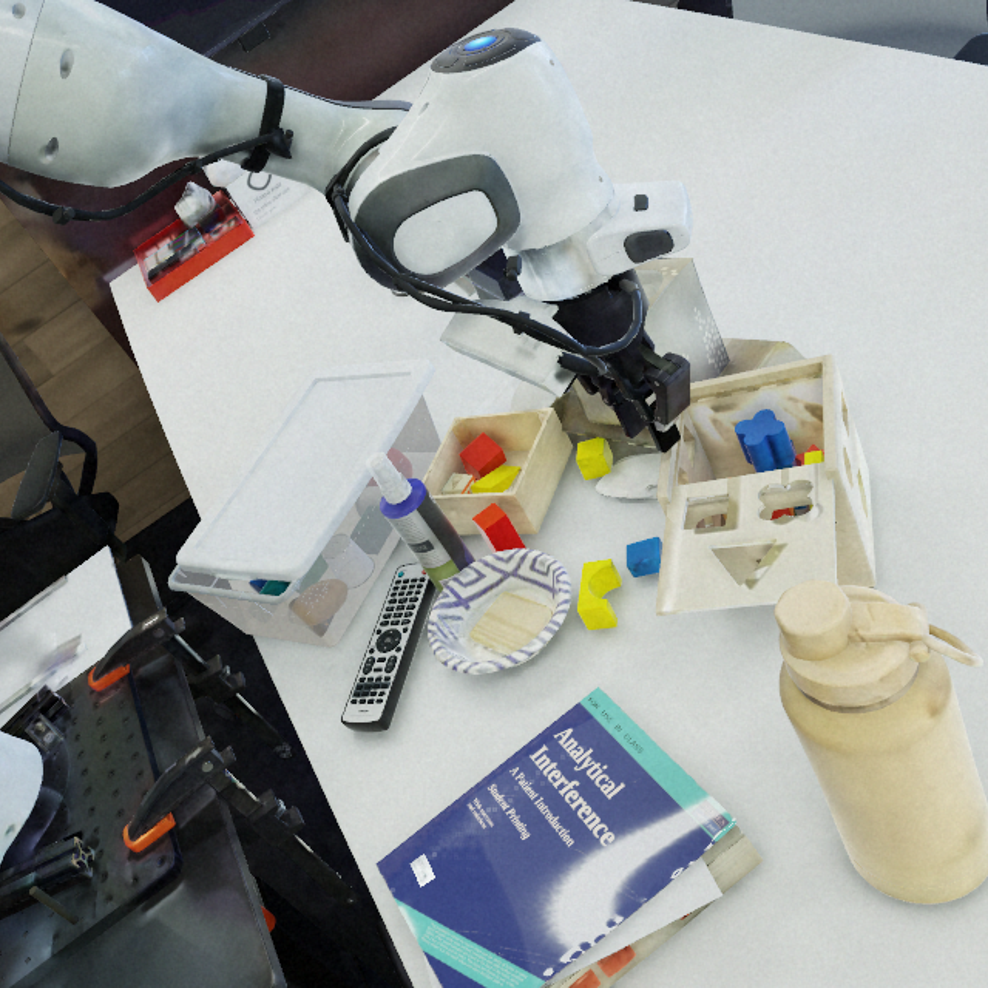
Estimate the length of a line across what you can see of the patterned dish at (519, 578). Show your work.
Actual span ≈ 15.1 cm
Edge pixels: (444, 666), (553, 557)
Span in pixels = sqrt((553 - 444)^2 + (666 - 557)^2) = 154 px
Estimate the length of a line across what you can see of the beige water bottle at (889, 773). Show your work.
Actual span ≈ 8.7 cm
Edge pixels: (822, 793), (970, 751)
Span in pixels = sqrt((970 - 822)^2 + (793 - 751)^2) = 154 px
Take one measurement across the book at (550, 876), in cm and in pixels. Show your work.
Actual span ≈ 23.6 cm
Edge pixels: (433, 970), (685, 770)
Span in pixels = sqrt((685 - 433)^2 + (970 - 770)^2) = 322 px
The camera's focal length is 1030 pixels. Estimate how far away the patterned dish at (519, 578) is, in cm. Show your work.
Depth = focal length * actual span / span in pixels = 1030 * 15.1 / 154 = 101.0 cm
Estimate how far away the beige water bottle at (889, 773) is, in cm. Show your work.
Depth = focal length * actual span / span in pixels = 1030 * 8.7 / 154 = 58.2 cm
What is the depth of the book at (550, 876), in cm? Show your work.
Depth = focal length * actual span / span in pixels = 1030 * 23.6 / 322 = 75.5 cm
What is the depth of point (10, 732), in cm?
98.3
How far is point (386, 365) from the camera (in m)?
1.247
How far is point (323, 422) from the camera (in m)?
1.237
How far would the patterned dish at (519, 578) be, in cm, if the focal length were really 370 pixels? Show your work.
Depth = focal length * actual span / span in pixels = 370 * 15.1 / 154 = 36.3 cm
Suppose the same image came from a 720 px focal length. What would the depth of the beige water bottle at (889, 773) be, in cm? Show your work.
Depth = focal length * actual span / span in pixels = 720 * 8.7 / 154 = 40.7 cm
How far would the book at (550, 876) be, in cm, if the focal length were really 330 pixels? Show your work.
Depth = focal length * actual span / span in pixels = 330 * 23.6 / 322 = 24.2 cm
